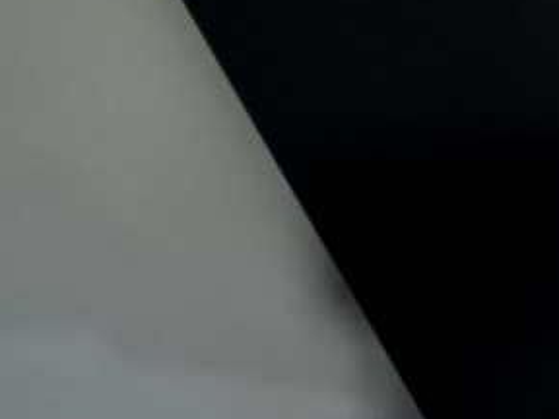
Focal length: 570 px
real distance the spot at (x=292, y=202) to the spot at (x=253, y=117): 25 millimetres
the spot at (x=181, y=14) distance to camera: 124 millimetres
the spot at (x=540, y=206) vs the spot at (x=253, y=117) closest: the spot at (x=540, y=206)
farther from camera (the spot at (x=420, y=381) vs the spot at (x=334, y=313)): the spot at (x=334, y=313)
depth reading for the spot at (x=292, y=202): 124 millimetres
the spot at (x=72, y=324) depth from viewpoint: 138 millimetres
